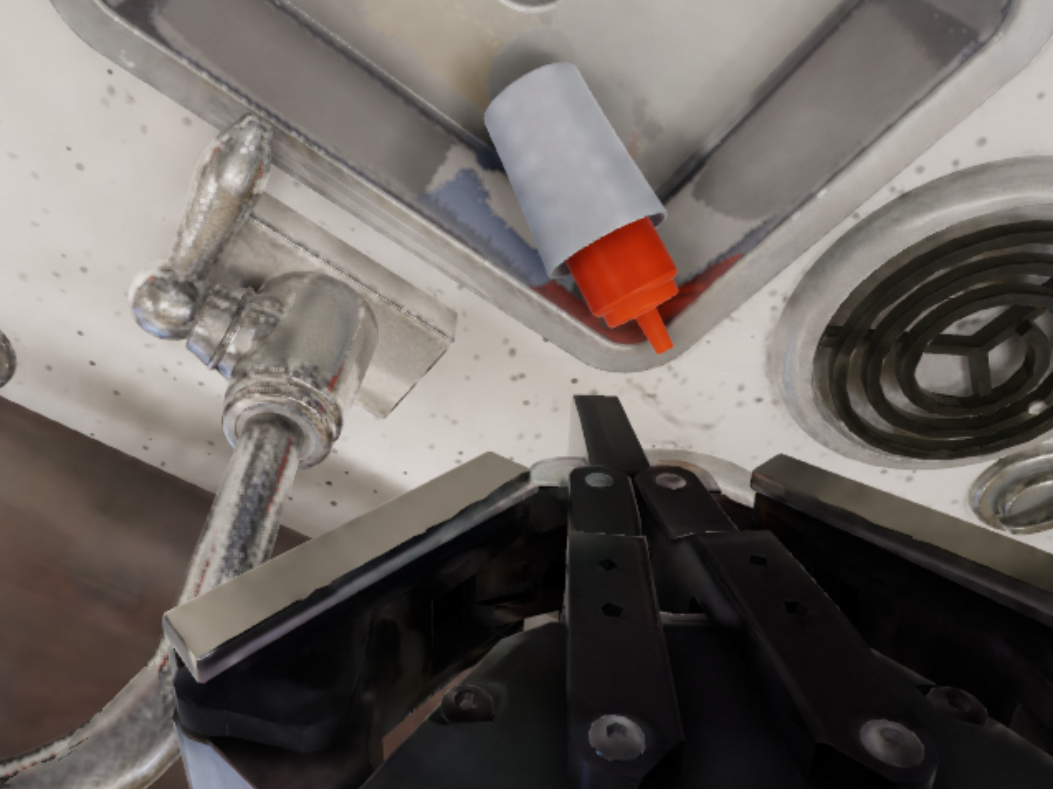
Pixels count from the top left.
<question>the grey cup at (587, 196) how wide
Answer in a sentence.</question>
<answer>Side to side, the width of the grey cup at (587, 196) is about 4.1cm.</answer>
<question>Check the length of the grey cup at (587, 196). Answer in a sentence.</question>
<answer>The real-world length of the grey cup at (587, 196) comes to approximately 6.5cm.</answer>
